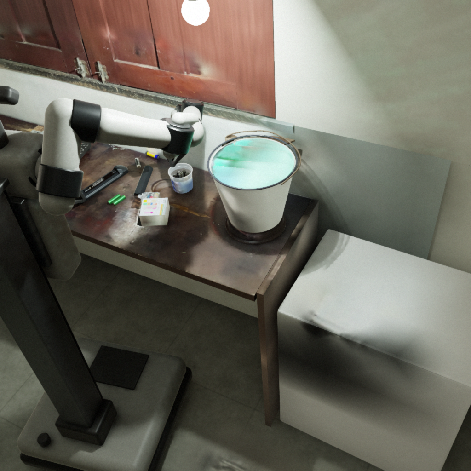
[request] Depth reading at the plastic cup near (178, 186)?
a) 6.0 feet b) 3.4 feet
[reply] a
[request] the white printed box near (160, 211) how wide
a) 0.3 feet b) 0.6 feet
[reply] a
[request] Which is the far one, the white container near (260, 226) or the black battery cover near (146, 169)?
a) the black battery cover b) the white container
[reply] a
